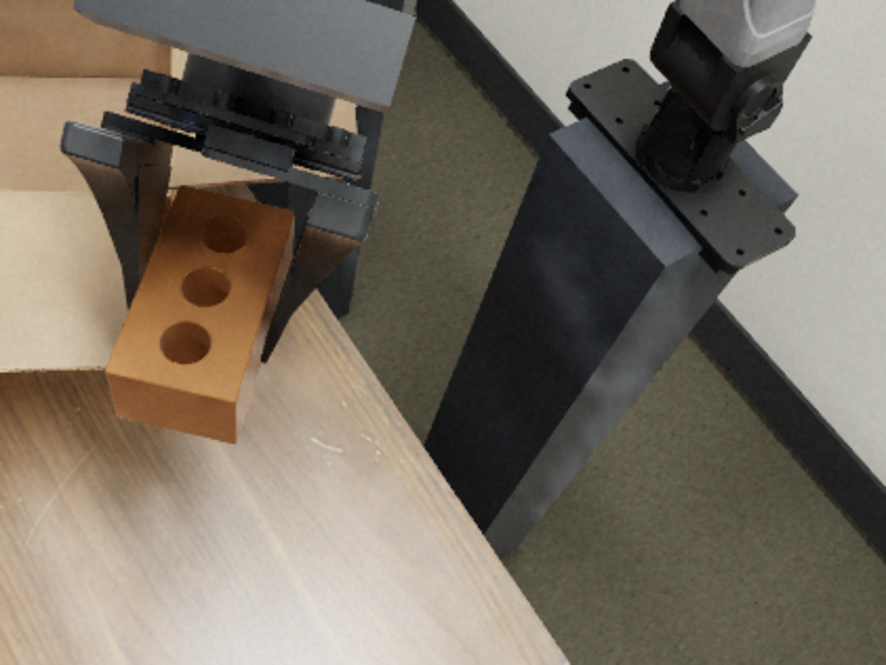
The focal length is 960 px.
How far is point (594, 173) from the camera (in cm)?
72.7
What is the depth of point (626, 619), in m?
1.488
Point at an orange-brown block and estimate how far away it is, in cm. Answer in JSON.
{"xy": [186, 371], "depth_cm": 37.9}
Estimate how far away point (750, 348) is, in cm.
161.3
